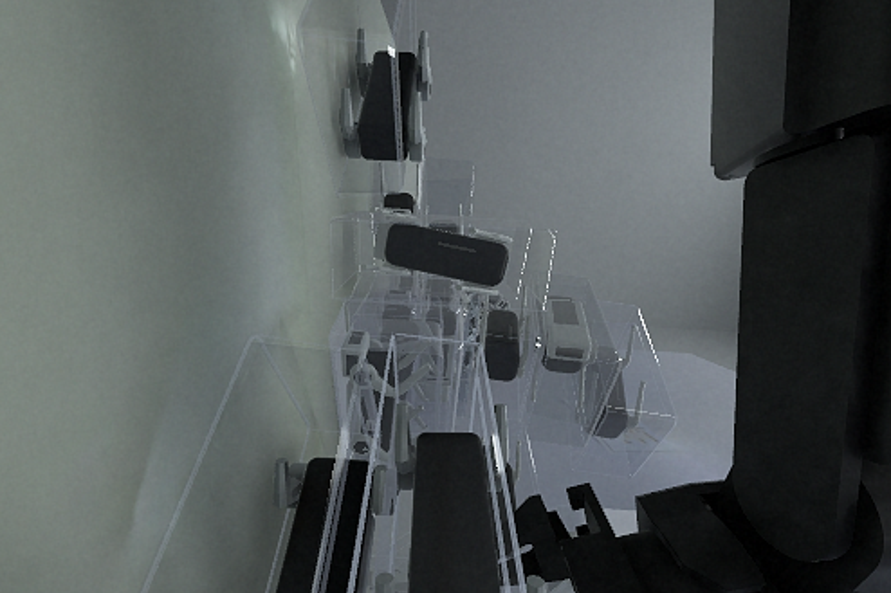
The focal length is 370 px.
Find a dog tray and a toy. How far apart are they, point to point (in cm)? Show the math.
Dog tray: pixel (367, 103), depth ≈ 22.3 cm
Toy: pixel (383, 262), depth ≈ 26.4 cm
Offset across the image ≈ 8.6 cm
Depth offset = 26.4 - 22.3 = 4.1 cm
Total distance = √(offset across the image² + depth offset²) = √(8.6² + 4.1²) = 9.5 cm
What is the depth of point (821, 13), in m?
0.104
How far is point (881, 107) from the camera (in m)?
0.097
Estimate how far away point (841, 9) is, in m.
0.100
